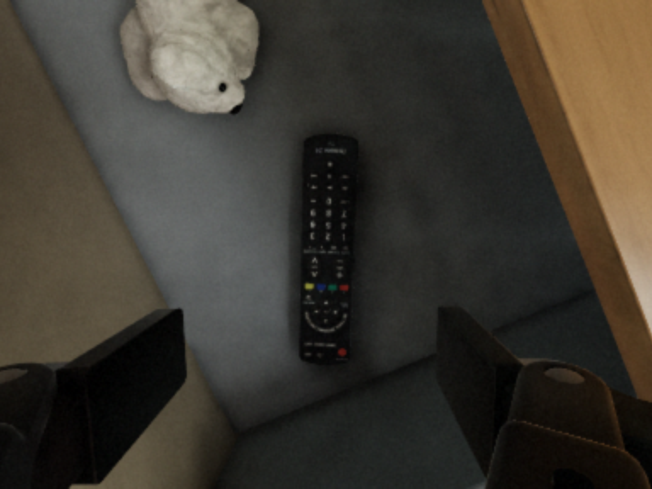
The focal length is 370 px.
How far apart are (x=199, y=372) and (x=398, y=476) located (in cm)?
22.6

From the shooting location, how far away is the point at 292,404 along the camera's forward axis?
1.255ft

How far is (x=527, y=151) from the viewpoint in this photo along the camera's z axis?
0.331 m

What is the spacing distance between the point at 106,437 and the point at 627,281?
14.6cm

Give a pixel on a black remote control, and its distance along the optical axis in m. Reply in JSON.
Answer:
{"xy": [330, 326], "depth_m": 0.343}

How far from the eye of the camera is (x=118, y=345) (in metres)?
0.074

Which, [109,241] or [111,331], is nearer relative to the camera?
[111,331]

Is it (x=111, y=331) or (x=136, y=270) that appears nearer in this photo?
(x=111, y=331)

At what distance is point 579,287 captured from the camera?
34.3 cm

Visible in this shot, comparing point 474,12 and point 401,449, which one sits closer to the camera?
point 401,449

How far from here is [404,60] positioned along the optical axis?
1.083 feet

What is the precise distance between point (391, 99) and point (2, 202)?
1.009 feet

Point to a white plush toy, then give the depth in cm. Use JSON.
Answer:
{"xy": [187, 38], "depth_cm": 27.9}

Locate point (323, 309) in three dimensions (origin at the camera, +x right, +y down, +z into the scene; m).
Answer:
(-0.002, 0.060, 0.340)

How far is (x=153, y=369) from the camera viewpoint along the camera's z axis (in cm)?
8.5

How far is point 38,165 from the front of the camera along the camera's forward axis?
30.0cm

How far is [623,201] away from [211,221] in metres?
0.327

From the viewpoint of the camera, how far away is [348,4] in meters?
0.328

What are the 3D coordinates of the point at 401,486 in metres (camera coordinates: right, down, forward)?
(0.049, 0.154, 0.232)
